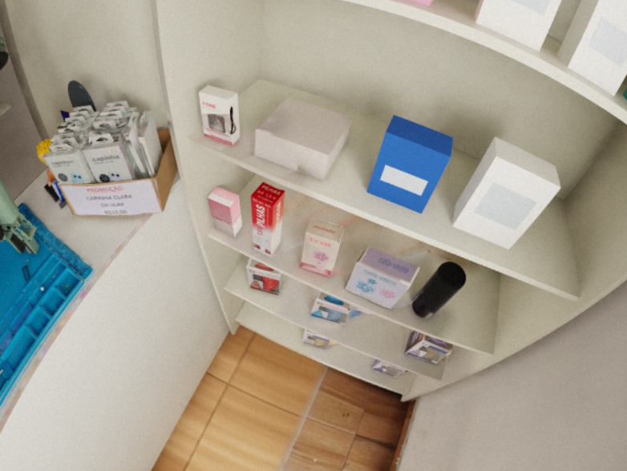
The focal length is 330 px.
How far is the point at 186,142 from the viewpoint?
626 mm

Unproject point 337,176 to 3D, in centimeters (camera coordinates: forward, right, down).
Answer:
(59.6, 4.5, -11.0)

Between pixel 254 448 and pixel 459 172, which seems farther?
pixel 254 448

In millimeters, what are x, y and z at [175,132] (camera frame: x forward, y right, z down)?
(577, -274, -196)

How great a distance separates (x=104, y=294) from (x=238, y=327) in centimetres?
103.1

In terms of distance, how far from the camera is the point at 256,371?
1.441 m

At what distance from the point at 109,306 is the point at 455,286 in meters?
0.765

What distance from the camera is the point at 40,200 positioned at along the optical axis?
0.617 meters

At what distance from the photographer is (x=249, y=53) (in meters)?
0.684

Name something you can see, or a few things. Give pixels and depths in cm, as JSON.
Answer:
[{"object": "brown cardboard box", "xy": [151, 196], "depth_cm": 58.8}, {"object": "earphone box", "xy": [220, 106], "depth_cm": 54.7}, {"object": "black cylinder", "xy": [442, 288], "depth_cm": 68.2}, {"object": "plain white box", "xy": [277, 138], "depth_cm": 55.4}, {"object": "tall red battery box", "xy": [263, 241], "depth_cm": 82.4}, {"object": "blue silicone repair mat", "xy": [31, 310], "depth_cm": 46.3}]

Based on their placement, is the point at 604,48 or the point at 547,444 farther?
the point at 547,444

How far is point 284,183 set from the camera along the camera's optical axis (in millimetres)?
582

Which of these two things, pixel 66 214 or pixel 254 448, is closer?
pixel 66 214

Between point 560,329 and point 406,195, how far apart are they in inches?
20.22

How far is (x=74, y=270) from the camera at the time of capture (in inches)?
20.97

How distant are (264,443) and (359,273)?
1030mm

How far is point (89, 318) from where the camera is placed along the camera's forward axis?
1.816ft

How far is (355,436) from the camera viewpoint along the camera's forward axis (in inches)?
50.89
